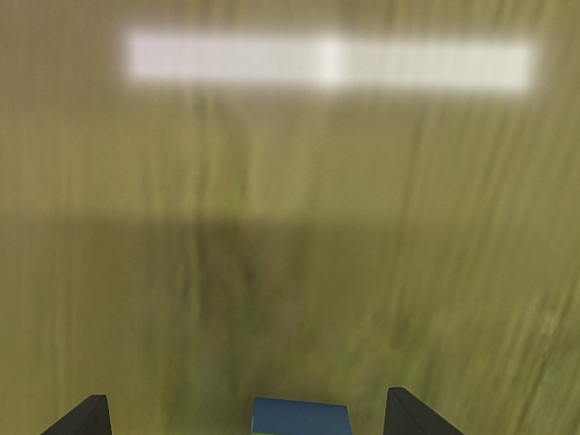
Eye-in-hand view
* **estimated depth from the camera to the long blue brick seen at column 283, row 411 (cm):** 18.7
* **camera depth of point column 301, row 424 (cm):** 18.2
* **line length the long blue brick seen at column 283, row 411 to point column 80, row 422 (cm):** 10.5
